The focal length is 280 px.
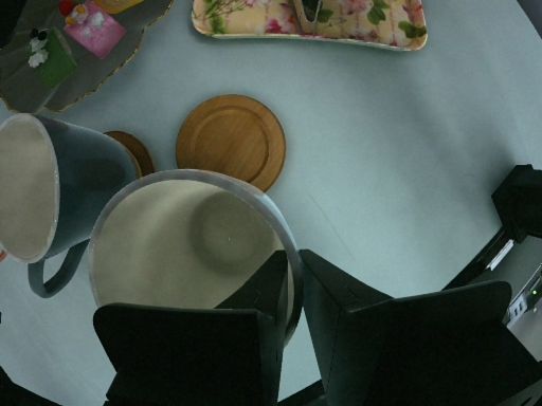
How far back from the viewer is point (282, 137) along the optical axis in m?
0.214

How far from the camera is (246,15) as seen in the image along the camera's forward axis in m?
0.204

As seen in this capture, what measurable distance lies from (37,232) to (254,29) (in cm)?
23.5

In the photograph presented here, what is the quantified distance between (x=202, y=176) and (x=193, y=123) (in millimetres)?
147

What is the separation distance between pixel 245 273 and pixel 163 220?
0.232 ft

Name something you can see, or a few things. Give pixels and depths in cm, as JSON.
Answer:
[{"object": "green cake", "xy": [56, 56], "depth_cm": 16.7}, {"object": "pink cake slice", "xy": [92, 30], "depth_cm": 16.4}]

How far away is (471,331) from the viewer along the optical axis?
36mm

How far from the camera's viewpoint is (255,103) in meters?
0.211

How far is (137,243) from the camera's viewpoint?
0.124 m

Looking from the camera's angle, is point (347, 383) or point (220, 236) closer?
point (347, 383)

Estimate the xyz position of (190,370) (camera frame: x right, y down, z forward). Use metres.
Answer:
(-0.014, 0.028, 0.039)

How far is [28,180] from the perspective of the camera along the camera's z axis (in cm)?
14.5

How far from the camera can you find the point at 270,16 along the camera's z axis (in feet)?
0.671

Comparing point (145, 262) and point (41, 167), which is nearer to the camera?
point (145, 262)

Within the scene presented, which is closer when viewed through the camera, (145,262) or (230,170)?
(145,262)

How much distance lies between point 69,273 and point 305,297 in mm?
180

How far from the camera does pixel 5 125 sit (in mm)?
101

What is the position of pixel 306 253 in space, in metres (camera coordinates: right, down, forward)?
(0.013, 0.019, 0.101)
